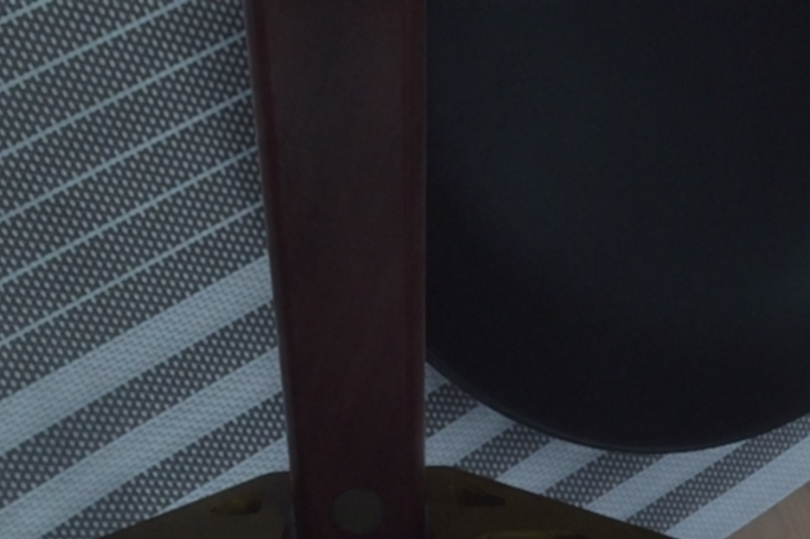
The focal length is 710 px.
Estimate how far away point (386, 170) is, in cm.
6.2
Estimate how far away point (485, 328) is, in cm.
17.8
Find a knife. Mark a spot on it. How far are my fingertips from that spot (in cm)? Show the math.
Where the fingertips would meet: pixel (361, 499), depth ≈ 9.6 cm
Knife: pixel (336, 145), depth ≈ 6.2 cm
Forward = object depth - fingertip depth = 6.2 - 9.6 = -3.4 cm
Right of the fingertips ≈ -0.3 cm
Down from the fingertips ≈ -3.9 cm
Total distance = √(forward² + right² + down²) = √((-3.4)² + (-0.3)² + (-3.9)²) = 5.2 cm
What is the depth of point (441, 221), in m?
0.179
